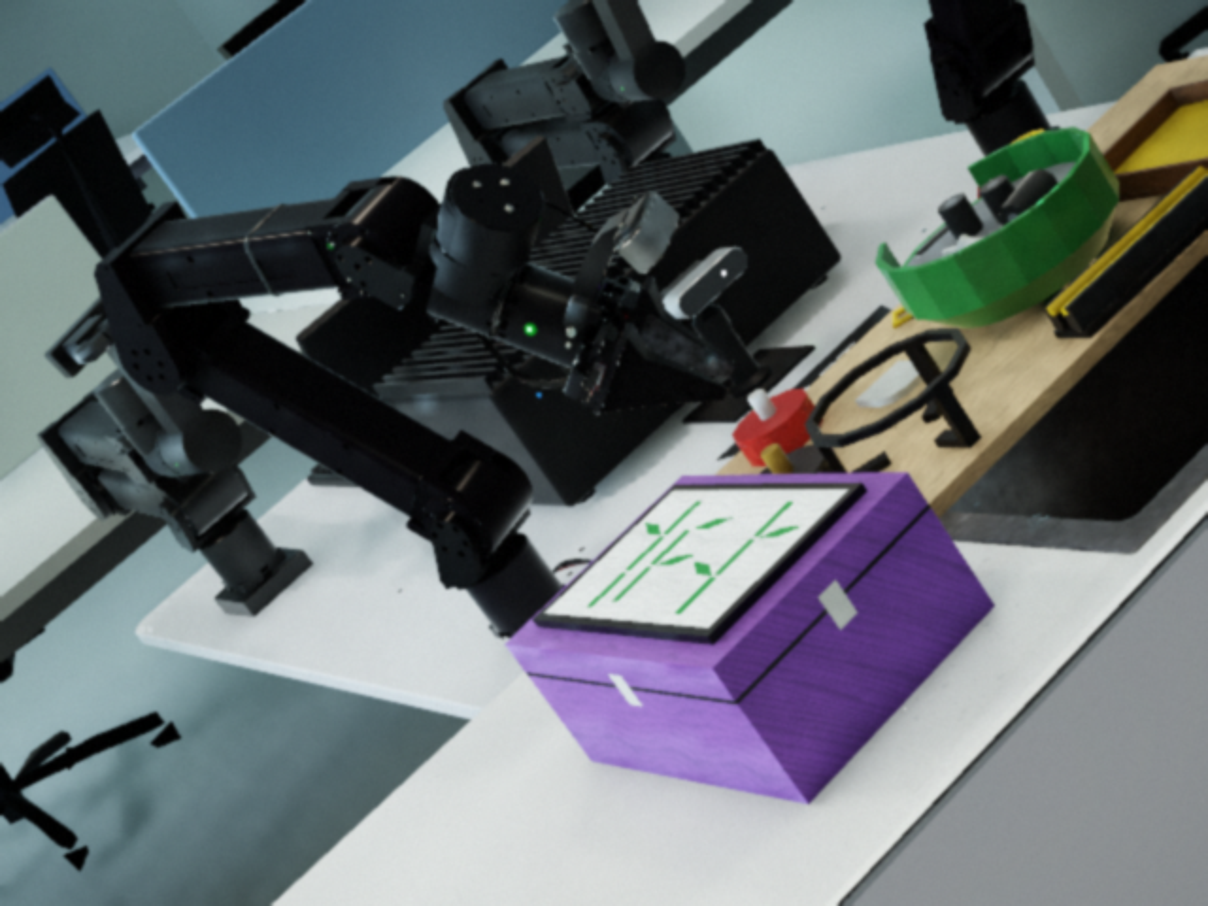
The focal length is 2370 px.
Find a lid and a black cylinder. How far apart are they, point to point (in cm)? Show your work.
Lid: at (769, 425), depth: about 158.8 cm
Black cylinder: at (961, 223), depth: about 158.4 cm
Gap across the image: about 18.7 cm
Depth gap = 158.8 - 158.4 = 0.4 cm
Distance = sqrt(gap across the image^2 + depth gap^2) = sqrt(18.7^2 + 0.4^2) = 18.7 cm
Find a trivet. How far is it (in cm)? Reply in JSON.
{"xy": [946, 404], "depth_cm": 141.0}
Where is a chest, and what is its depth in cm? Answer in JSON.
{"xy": [733, 695], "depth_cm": 118.1}
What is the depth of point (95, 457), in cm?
238.8
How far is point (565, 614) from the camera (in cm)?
133.6
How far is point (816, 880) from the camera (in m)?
1.138
